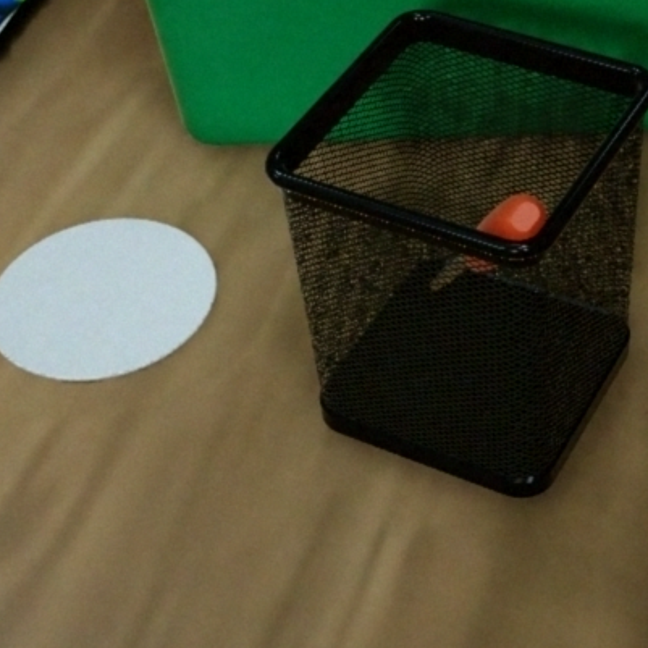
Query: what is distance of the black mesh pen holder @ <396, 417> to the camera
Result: Around 45 centimetres.
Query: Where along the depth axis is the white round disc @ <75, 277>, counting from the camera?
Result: 51 centimetres, roughly.
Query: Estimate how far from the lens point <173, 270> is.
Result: It's 51 centimetres away.
